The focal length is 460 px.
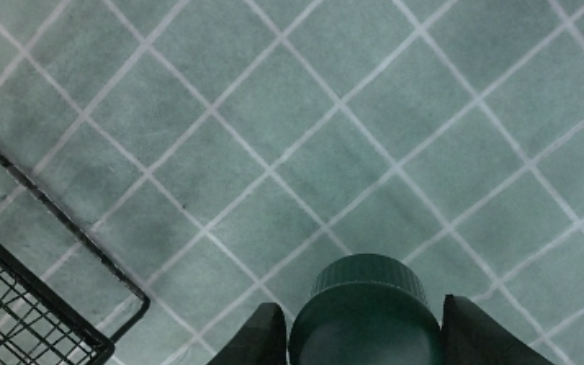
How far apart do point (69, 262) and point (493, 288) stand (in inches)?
8.68

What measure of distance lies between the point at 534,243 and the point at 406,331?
147 millimetres

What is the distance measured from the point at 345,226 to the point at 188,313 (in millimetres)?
99

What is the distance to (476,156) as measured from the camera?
206 millimetres

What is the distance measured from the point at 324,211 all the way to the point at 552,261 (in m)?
0.114

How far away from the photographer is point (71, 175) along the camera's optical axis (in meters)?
0.247

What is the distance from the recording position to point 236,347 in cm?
9.2

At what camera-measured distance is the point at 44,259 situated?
0.847ft

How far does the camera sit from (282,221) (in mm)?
232

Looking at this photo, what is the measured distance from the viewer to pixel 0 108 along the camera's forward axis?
24.5 cm

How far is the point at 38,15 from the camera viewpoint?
230mm

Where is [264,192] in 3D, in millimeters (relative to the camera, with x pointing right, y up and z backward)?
(-12, -6, -230)

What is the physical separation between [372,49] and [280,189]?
7.8cm

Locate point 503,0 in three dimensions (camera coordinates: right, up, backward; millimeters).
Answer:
(90, 76, -189)

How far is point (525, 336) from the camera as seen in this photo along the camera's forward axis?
0.725ft

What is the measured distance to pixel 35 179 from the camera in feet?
0.828

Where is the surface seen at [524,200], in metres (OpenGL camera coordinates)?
(0.111, -0.009, -0.206)

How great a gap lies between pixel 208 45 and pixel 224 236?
9.2cm
